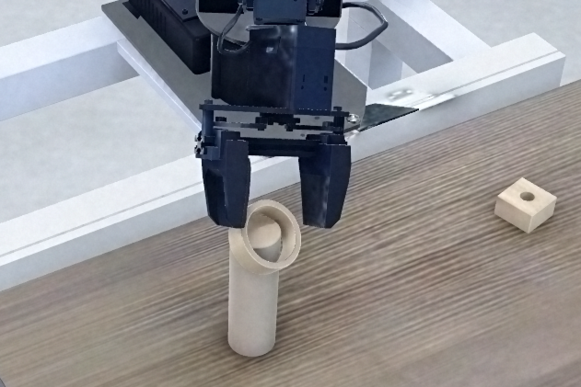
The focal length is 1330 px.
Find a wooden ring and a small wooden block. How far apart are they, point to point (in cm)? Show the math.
Wooden ring: pixel (245, 255), depth ≈ 75.2 cm
Small wooden block: pixel (533, 201), depth ≈ 90.7 cm
Difference in the image plane ≈ 20.4 cm
Depth difference = 90.7 - 75.2 = 15.5 cm
Total distance = √(difference in the image plane² + depth difference²) = √(20.4² + 15.5²) = 25.6 cm
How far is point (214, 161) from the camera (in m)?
0.741
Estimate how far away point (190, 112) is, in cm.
100.8
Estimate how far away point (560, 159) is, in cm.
96.5
